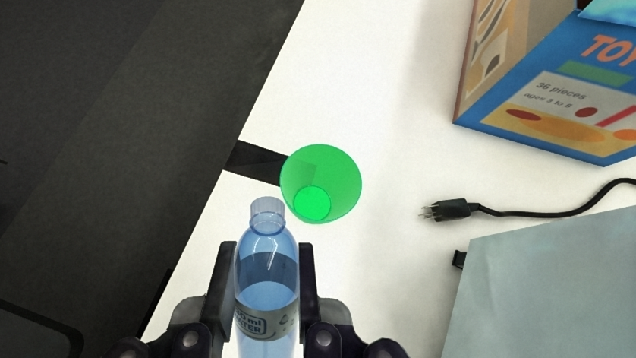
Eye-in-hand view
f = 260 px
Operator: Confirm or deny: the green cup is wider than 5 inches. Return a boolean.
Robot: False
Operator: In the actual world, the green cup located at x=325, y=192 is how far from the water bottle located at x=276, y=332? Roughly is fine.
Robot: 9 inches.
